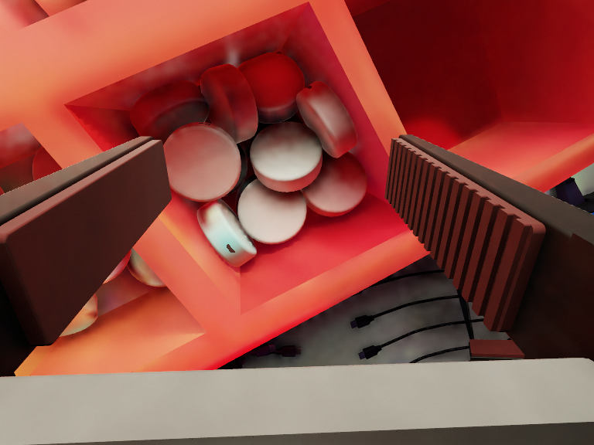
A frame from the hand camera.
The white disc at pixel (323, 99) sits one hundred ninety-eight millimetres from the camera.
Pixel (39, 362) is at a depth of two hundred twenty-seven millimetres.
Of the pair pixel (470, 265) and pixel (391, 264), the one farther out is pixel (391, 264).
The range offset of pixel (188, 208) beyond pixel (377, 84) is forty-five millimetres.
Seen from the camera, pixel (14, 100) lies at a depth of one hundred forty-nine millimetres.
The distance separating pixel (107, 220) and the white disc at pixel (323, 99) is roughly one hundred fifty-five millimetres.
